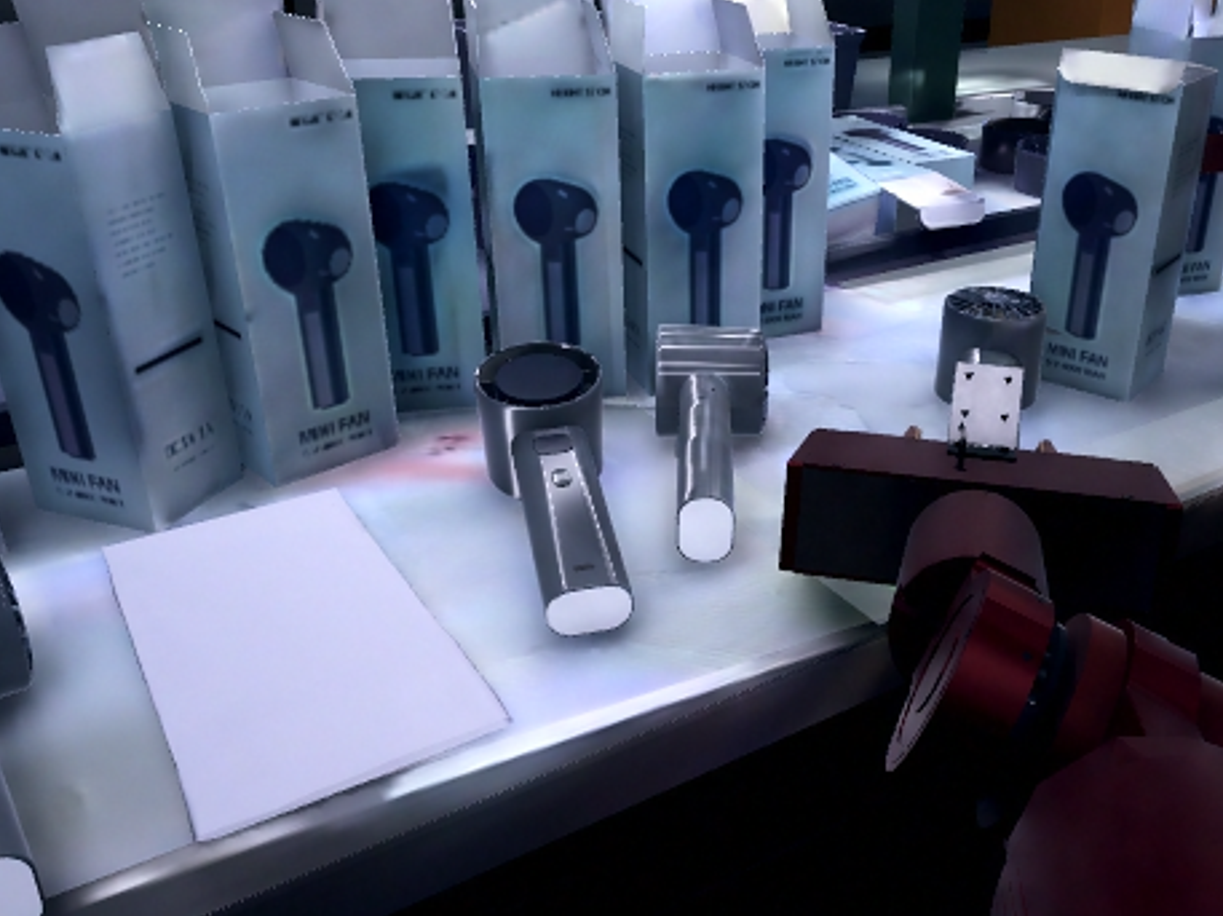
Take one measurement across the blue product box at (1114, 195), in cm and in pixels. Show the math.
True size ≈ 18.9 cm
Endpoints: (1078, 390), (1141, 56)
Size in pixels = √((1141 - 1078)² + (390 - 56)²) = 340 px
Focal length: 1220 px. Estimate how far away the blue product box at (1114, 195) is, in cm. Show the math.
Depth = focal length · true size / size in pixels = 1220 · 18.9 / 340 = 67.8 cm
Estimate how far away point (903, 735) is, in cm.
31.2
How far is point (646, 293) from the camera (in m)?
0.677
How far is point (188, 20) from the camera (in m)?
0.549
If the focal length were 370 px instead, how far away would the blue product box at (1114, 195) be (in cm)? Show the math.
Depth = focal length · true size / size in pixels = 370 · 18.9 / 340 = 20.6 cm
